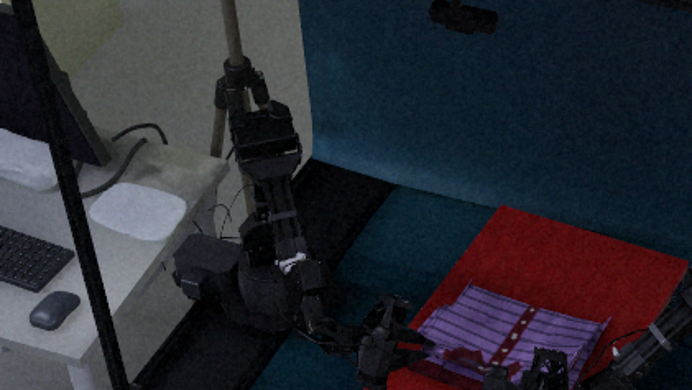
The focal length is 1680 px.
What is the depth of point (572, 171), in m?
3.08
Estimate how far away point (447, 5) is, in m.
2.17
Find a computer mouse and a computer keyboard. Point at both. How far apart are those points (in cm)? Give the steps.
Computer mouse: at (56, 311), depth ≈ 298.8 cm
Computer keyboard: at (17, 262), depth ≈ 310.3 cm
Difference across the image ≈ 14.3 cm
Depth difference = 310.3 - 298.8 = 11.5 cm
Distance = √(difference across the image² + depth difference²) = √(14.3² + 11.5²) = 18.4 cm
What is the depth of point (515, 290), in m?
2.91
